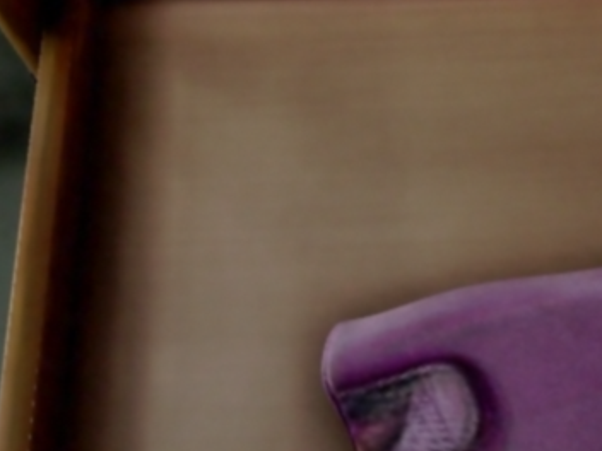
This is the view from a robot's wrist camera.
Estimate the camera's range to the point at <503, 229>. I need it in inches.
Roughly 9.9 inches from the viewpoint.
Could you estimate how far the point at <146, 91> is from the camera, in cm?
The depth is 28.1 centimeters.
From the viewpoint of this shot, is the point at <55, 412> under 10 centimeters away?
No.
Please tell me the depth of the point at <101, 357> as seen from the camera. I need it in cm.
Its depth is about 24.4 centimeters.
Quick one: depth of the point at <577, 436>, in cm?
19.6 centimeters from the camera.
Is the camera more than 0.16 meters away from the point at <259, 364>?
Yes.
